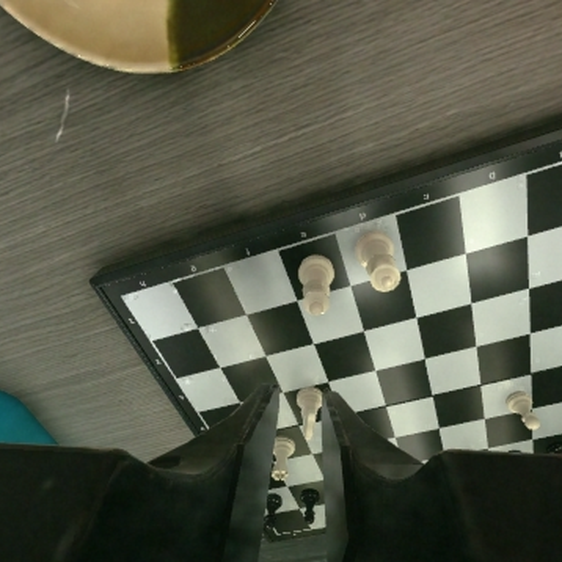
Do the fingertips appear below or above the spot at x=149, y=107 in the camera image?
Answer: In the camera image, the fingertips are below the spot at x=149, y=107.
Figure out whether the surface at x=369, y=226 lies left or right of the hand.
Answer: Aligning the TCP with the surface at x=369, y=226 requires a shift to the right.
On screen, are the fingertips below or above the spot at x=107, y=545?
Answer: In the frame, the fingertips are above the spot at x=107, y=545.
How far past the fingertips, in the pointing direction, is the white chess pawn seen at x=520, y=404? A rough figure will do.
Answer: The approach depth from the fingertips to the white chess pawn seen at x=520, y=404 is about 0.05 m.
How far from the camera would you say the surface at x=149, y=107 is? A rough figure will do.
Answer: In this image, the depth of the surface at x=149, y=107 is roughly 0.18 m.
